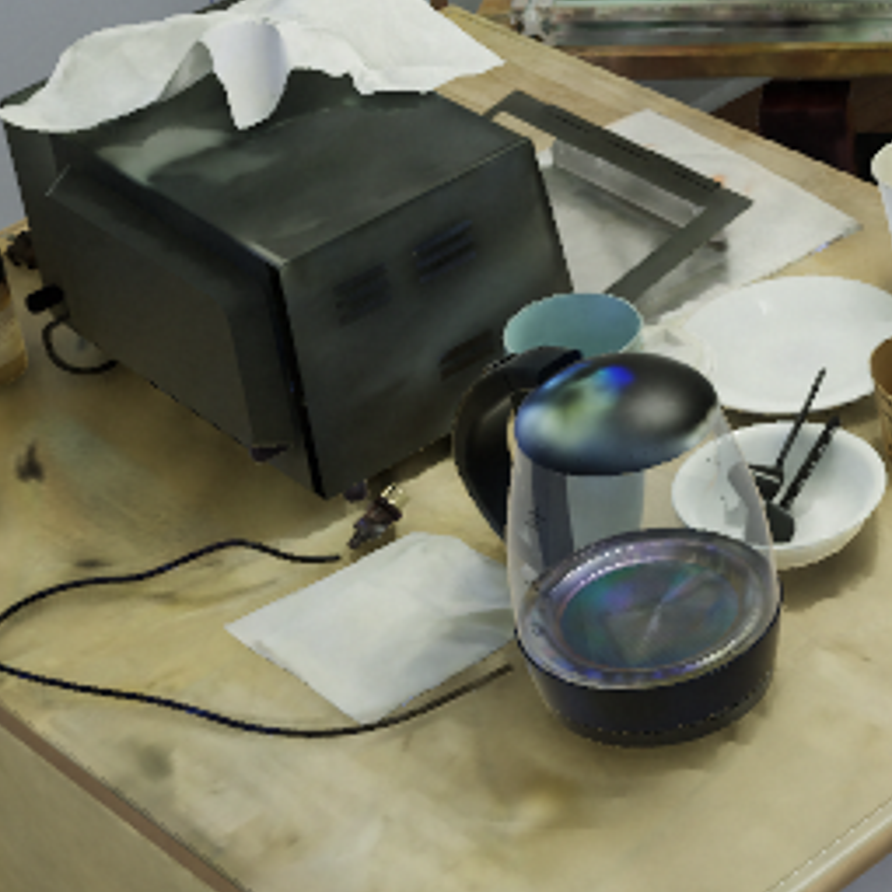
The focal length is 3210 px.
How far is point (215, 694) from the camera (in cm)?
201.6
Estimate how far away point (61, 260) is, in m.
2.252
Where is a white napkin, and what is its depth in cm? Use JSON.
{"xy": [418, 596], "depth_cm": 207.6}
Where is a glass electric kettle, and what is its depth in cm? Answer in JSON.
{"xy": [603, 526], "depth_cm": 184.4}
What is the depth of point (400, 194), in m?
2.109
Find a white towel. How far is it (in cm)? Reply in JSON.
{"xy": [341, 33], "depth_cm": 223.8}
